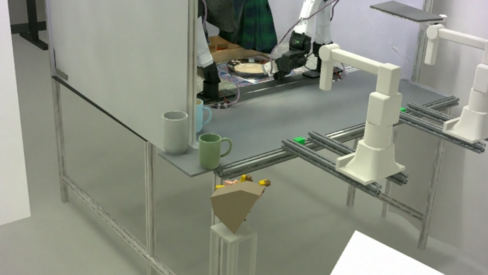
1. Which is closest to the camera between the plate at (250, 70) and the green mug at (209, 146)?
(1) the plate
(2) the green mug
(2) the green mug
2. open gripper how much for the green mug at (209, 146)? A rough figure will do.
0.1 m
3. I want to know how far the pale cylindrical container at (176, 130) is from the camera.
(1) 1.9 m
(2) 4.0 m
(1) 1.9 m
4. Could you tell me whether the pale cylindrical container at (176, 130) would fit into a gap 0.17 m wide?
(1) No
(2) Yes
(2) Yes
